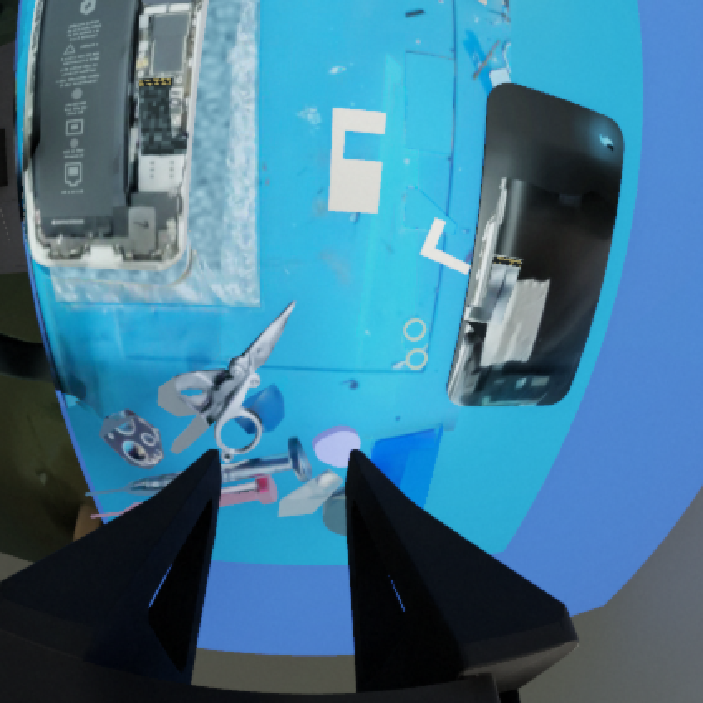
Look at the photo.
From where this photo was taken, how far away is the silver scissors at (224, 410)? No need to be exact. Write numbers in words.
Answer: Seventeen centimetres.
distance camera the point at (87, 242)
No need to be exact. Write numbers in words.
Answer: Twelve centimetres.
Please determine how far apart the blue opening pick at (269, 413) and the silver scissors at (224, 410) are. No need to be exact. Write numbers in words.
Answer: Two centimetres.
